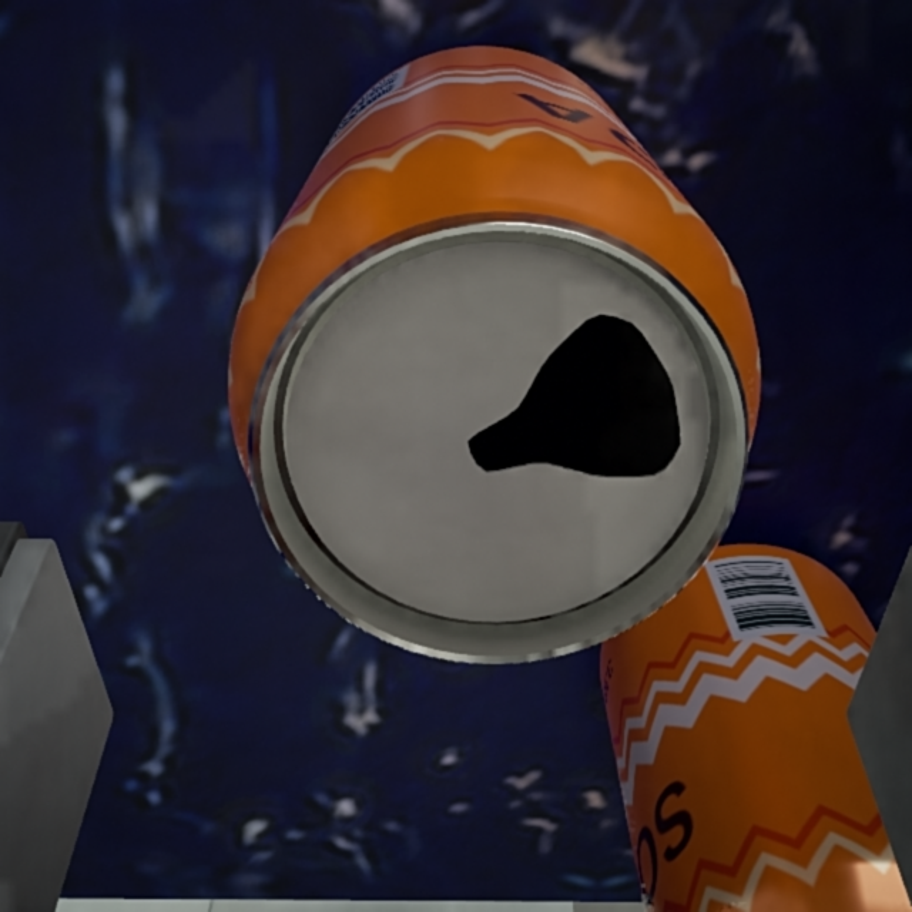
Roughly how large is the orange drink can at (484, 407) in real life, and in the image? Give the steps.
Actual size ~ 6.6 cm
Edges: (357, 627), (639, 144)
Size in pixels = sqrt((639 - 357)**2 + (627 - 144)**2) = 559 px
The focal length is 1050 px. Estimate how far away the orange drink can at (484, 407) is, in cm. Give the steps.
Depth = focal length * actual size / size in pixels = 1050 * 6.6 / 559 = 12.4 cm
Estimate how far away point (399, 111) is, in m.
0.142
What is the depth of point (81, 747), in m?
0.102
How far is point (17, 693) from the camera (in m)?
0.087
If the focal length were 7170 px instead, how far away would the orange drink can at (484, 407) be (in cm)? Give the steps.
Depth = focal length * actual size / size in pixels = 7170 * 6.6 / 559 = 84.7 cm
